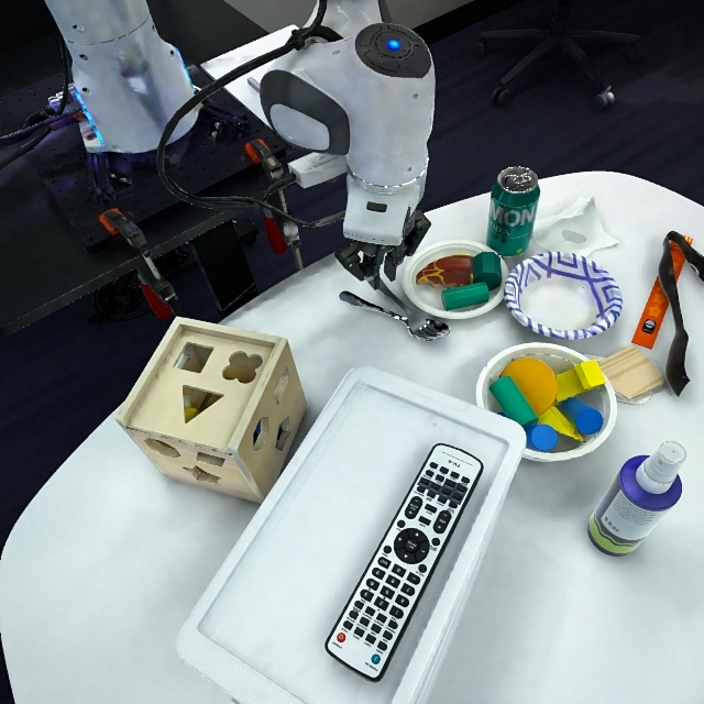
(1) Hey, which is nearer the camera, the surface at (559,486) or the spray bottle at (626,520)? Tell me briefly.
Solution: That would be the spray bottle at (626,520).
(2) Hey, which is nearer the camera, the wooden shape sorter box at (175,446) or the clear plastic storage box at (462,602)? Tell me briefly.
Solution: That would be the clear plastic storage box.
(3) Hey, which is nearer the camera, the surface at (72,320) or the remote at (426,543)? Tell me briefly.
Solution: That would be the remote at (426,543).
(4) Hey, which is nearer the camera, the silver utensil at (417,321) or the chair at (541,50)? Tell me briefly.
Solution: That would be the silver utensil.
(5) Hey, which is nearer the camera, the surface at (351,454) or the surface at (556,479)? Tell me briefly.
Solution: That would be the surface at (351,454).
